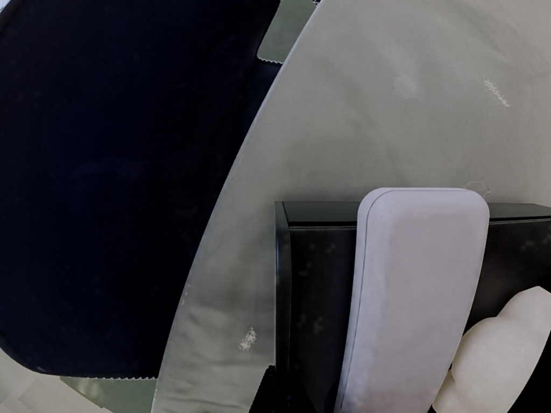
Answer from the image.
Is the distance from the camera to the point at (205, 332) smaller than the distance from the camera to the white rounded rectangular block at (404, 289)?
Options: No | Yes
No
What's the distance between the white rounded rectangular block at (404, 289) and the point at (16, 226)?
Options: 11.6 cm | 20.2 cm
20.2 cm
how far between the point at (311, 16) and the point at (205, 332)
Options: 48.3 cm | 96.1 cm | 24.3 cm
24.3 cm
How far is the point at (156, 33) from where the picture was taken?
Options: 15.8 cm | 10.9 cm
15.8 cm
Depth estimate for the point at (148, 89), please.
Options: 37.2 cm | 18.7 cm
18.7 cm
